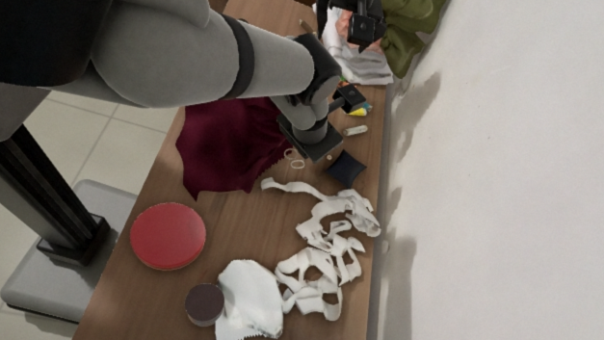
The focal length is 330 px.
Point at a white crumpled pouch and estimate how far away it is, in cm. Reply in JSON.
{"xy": [262, 297], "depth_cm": 54.9}
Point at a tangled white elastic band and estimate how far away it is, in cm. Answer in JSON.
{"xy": [305, 300], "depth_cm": 56.0}
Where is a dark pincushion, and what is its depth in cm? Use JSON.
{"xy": [343, 170], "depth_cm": 69.9}
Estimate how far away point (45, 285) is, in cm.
104.5
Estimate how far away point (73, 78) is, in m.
0.20
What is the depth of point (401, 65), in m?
0.79
